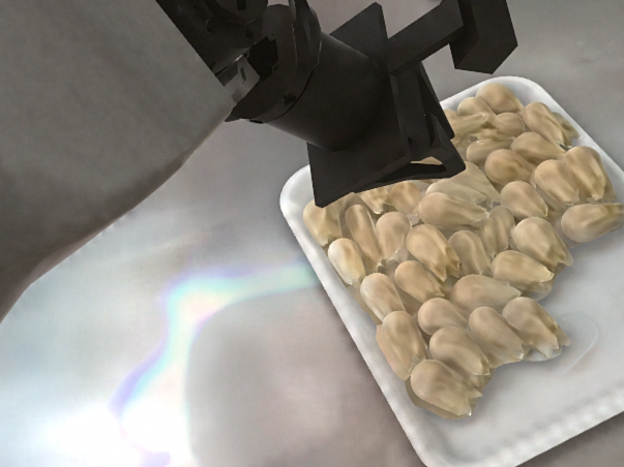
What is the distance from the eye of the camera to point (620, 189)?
0.697 meters

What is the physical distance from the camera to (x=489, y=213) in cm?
70.5

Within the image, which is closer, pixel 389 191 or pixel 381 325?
pixel 381 325

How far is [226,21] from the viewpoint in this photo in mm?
402

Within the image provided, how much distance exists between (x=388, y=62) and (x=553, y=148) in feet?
0.980

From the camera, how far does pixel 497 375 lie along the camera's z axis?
25.15 inches

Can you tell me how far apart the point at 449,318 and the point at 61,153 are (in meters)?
0.408

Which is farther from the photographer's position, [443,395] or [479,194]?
[479,194]

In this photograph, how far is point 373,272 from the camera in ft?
2.285

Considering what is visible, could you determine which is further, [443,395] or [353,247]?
[353,247]

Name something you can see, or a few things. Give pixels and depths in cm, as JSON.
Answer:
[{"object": "dumpling", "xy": [499, 342], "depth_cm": 63.1}]

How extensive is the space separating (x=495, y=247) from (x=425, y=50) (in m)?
0.272

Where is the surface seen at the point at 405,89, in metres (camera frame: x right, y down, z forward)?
(0.052, -0.081, 0.498)

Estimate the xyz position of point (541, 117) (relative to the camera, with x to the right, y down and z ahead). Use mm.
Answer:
(189, -96, 736)

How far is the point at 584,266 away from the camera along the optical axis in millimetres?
678

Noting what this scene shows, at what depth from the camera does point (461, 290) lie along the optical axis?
660 millimetres

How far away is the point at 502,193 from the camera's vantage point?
2.329 feet

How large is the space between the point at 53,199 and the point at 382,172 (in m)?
0.222
